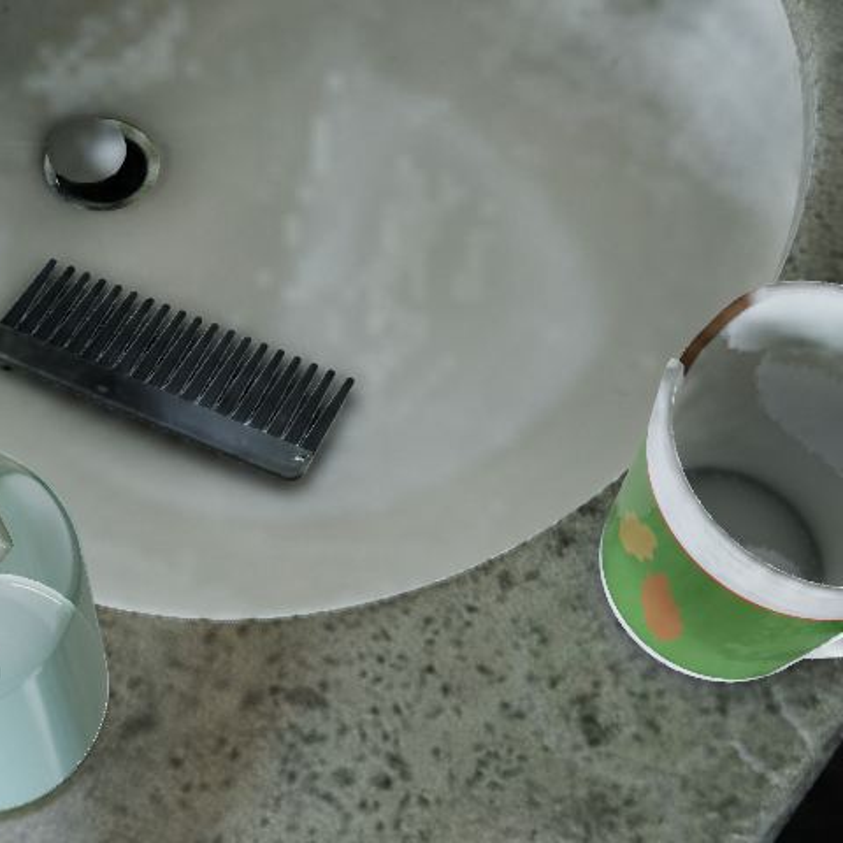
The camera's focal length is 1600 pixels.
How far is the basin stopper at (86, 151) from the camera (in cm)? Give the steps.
True size ≈ 3.6 cm
Opposite edges: (47, 151), (126, 151)
Size in the image = 126 - 47 = 79 px
Depth = focal length * true size / size in the image = 1600 * 3.6 / 79 = 72.9 cm
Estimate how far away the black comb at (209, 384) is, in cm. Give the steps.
True size ≈ 15.1 cm
Opposite edges: (14, 302), (326, 433)
Size in the image = sqrt((326 - 14)^2 + (433 - 302)^2) = 338 px
Depth = focal length * true size / size in the image = 1600 * 15.1 / 338 = 71.5 cm
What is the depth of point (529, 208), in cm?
72.7
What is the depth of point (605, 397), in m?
0.656
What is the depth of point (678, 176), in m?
0.696
